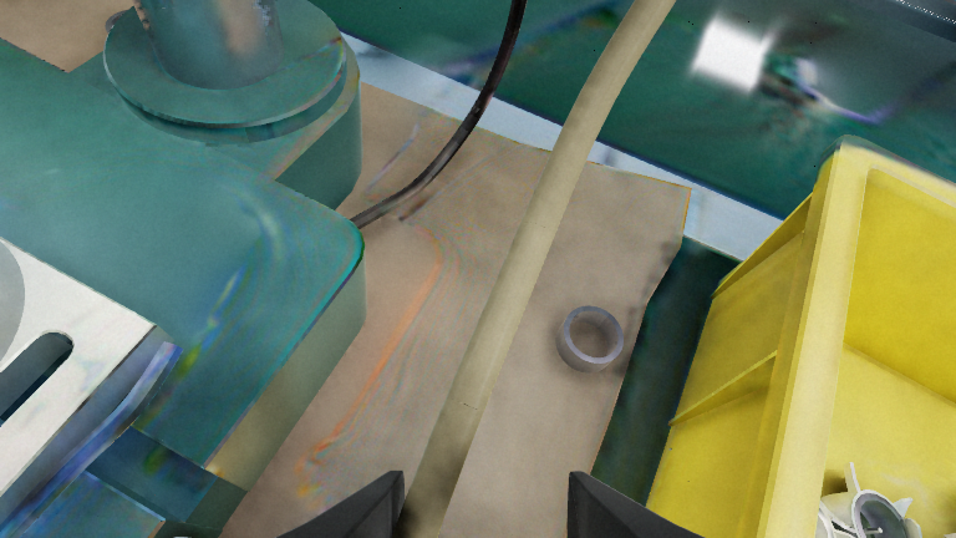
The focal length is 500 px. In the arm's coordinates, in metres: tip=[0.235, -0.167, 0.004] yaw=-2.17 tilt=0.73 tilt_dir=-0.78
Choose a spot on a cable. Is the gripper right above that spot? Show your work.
Cable: at (498, 65)
Going straight down, the gripper lands at: (446, 524)
Gap right in the image: about 0.009 m
Gap up in the image: about 0.159 m
Image right, in the arm's axes = (cos(yaw), sin(yaw)) = (cos(-2.17), sin(-2.17)) = (-0.564, -0.826)
Image up, in the arm's axes = (-sin(yaw), cos(yaw)) = (0.826, -0.564)
Move = gap right * image right + gap up * image up = 0.009 * (-0.564, -0.826) + 0.159 * (0.826, -0.564) = (0.126, -0.097) m
Goal = tip + move = (0.235, -0.167) + (0.126, -0.097) = (0.361, -0.264) m
Length of the move = sqrt(0.126^2 + (-0.097)^2) = 0.159 m
Lined up (within 0.02 m)? 0.159 >= 0.02, so no
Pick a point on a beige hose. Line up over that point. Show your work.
Beige hose: at (539, 234)
Going straight down, the gripper lands at: (446, 524)
Gap right in the image: about 0.005 m
Gap up in the image: about 0.042 m
Image right, in the arm's axes = (cos(yaw), sin(yaw)) = (cos(-2.17), sin(-2.17)) = (-0.564, -0.826)
Image up, in the arm's axes = (-sin(yaw), cos(yaw)) = (0.826, -0.564)
Move = gap right * image right + gap up * image up = 0.005 * (-0.564, -0.826) + 0.042 * (0.826, -0.564) = (0.032, -0.028) m
Goal = tip + move = (0.235, -0.167) + (0.032, -0.028) = (0.267, -0.195) m
Length of the move = sqrt(0.032^2 + (-0.028)^2) = 0.043 m
Lined up before the move (within 0.02 m)? 0.043 >= 0.02, so no
